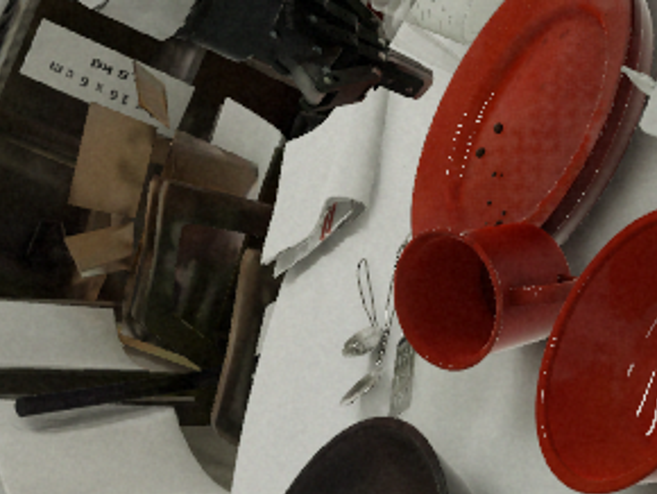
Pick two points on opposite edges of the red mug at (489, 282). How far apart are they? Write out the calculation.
True size ≈ 11.6 cm
Opposite edges: (396, 319), (563, 253)
Size in pixels = sqrt((563 - 396)^2 + (319 - 253)^2) = 180 px
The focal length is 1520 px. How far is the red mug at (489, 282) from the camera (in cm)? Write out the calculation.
Distance = focal length * true size / size in pixels = 1520 * 11.6 / 180 = 98.0 cm
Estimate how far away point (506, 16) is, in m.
1.160
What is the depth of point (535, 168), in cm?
106.9
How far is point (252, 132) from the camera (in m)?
2.723
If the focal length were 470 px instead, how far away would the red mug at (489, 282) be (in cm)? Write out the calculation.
Distance = focal length * true size / size in pixels = 470 * 11.6 / 180 = 30.3 cm
